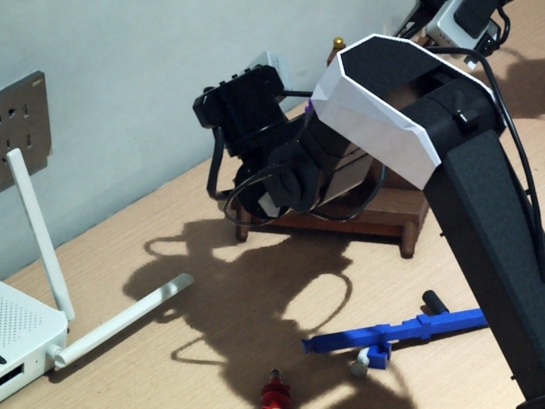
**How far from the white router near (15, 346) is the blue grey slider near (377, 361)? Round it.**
approx 31 cm

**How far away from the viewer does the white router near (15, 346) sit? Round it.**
Somewhere near 238 cm.

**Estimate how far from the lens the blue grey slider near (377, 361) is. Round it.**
Estimated at 238 cm.

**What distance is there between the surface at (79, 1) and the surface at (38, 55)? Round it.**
My estimate is 6 cm.

